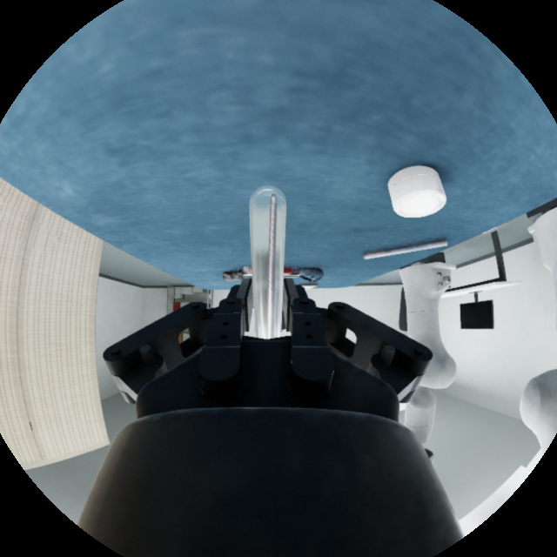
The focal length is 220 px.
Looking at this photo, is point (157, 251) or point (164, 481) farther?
point (157, 251)

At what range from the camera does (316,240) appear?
0.386 m

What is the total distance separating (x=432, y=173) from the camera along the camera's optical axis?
0.156 meters

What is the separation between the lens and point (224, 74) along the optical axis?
8.5 cm

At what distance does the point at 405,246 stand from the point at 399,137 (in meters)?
0.316

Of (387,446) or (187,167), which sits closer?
(387,446)

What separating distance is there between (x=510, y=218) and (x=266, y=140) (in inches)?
16.34

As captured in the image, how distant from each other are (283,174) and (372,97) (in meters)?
0.113

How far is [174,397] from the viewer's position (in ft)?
0.172

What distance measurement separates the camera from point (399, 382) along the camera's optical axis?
0.065m

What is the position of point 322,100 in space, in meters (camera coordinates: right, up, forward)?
(0.028, 0.115, 0.108)

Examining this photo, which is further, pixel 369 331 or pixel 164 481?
pixel 369 331

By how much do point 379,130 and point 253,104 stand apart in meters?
0.095

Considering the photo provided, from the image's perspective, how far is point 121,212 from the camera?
0.236 metres

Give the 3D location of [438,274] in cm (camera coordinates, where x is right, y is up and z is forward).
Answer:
(49.2, 1.2, 55.3)

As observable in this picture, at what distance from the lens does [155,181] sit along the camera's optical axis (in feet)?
0.608

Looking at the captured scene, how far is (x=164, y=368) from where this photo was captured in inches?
2.94
